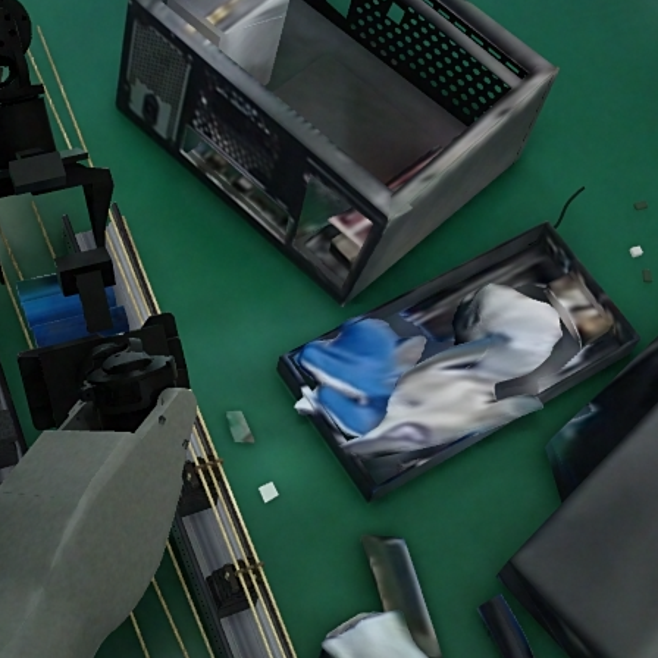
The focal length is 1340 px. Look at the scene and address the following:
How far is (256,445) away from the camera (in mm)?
1318

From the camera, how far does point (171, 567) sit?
1.25 m

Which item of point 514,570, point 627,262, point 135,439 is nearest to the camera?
point 135,439

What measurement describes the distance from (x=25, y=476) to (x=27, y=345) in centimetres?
43.4

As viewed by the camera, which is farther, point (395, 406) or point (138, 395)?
point (395, 406)

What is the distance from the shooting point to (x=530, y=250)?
1473 mm

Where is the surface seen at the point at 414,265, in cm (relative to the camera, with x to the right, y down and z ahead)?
(9.3, -6.9, 144.6)

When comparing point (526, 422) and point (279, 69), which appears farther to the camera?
point (279, 69)

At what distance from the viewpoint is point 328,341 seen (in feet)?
4.40

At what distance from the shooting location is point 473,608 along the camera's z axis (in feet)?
4.17

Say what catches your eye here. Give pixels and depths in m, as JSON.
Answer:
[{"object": "open computer case", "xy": [257, 125], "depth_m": 1.330}]

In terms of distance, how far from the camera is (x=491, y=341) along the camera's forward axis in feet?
4.49

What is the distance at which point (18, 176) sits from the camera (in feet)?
3.63

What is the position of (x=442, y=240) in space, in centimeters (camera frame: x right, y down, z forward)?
(12.5, -9.8, 146.7)

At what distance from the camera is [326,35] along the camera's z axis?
5.170ft

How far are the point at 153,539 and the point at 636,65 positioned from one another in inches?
38.88

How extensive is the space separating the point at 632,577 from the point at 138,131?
70.8cm

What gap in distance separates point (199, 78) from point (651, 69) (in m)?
0.60
